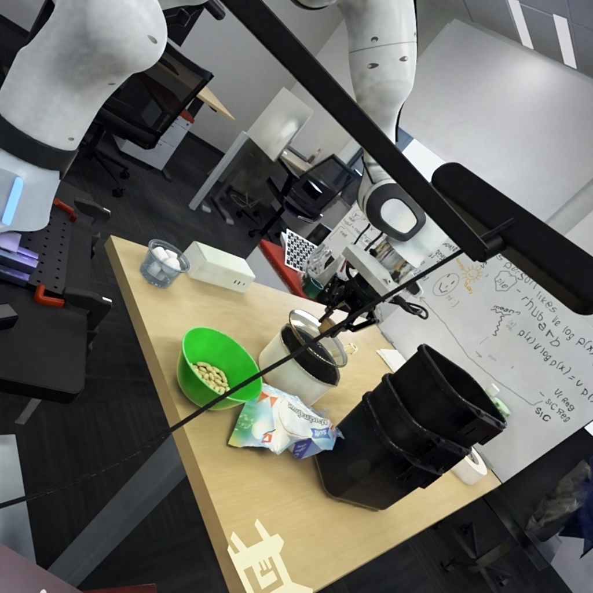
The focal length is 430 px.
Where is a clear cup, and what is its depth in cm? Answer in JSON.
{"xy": [153, 270], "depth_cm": 84.3}
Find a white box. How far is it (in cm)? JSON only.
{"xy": [220, 270], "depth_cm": 102.3}
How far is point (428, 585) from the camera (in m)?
2.043
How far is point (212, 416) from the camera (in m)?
0.695
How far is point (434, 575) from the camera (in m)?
2.128
